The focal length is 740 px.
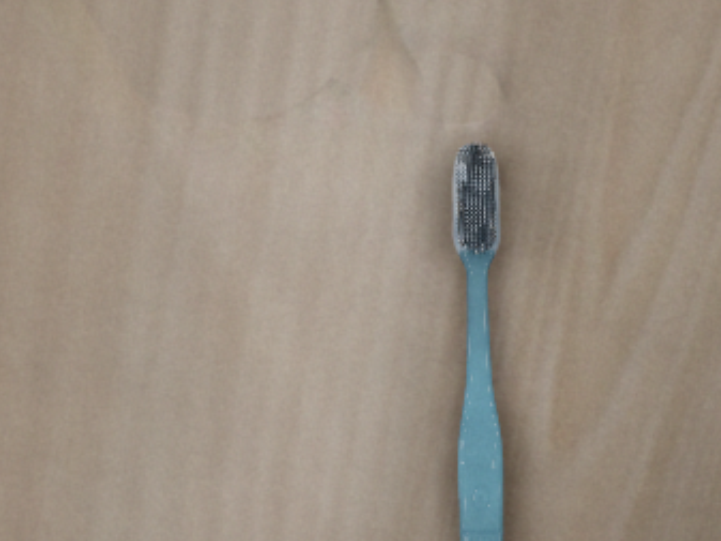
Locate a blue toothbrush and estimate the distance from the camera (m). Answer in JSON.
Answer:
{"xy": [482, 512], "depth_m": 0.190}

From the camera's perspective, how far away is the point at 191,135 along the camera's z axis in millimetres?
210

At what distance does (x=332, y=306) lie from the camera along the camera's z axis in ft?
0.67

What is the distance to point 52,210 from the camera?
0.709 ft

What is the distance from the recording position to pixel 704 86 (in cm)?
18.9

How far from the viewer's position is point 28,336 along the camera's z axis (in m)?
0.22

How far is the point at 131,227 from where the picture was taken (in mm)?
213

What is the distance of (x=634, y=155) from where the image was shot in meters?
0.19

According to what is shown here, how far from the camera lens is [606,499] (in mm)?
192
